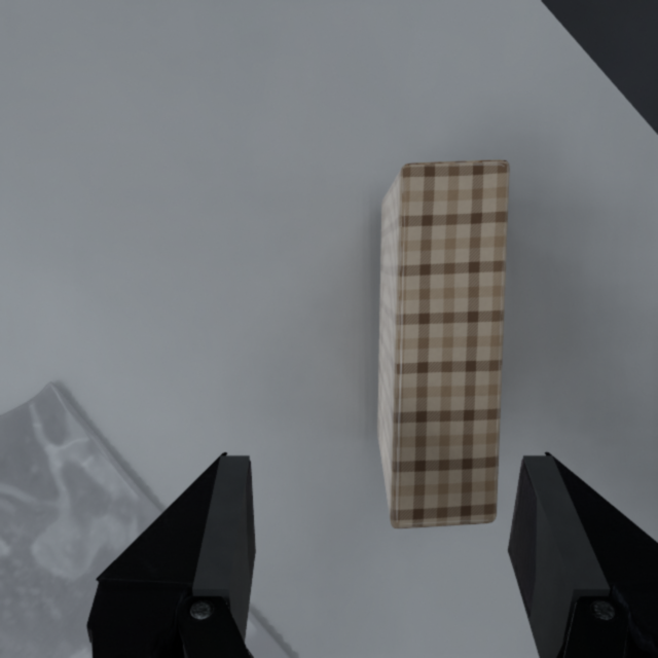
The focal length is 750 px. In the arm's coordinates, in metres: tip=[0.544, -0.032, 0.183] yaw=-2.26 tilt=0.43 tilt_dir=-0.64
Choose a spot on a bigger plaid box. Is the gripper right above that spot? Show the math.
Bigger plaid box: at (423, 391)
Going straight down, the gripper lands at: (365, 396)
Error right in the picture: about 0.014 m
Error up in the picture: about 0.016 m
Picture right, in the arm's axes = (cos(yaw), sin(yaw)) = (cos(-2.26), sin(-2.26)) = (-0.636, -0.772)
Picture up, in the arm's axes = (-sin(yaw), cos(yaw)) = (0.772, -0.636)
Move = error right * picture right + error up * picture up = 0.014 * (-0.636, -0.772) + 0.016 * (0.772, -0.636) = (0.003, -0.021) m
New position = tip + move = (0.544, -0.032) + (0.003, -0.021) = (0.547, -0.053) m
Length of the move = sqrt(0.003^2 + (-0.021)^2) = 0.021 m
Lined up (within 0.02 m)? 0.021 >= 0.02, so no
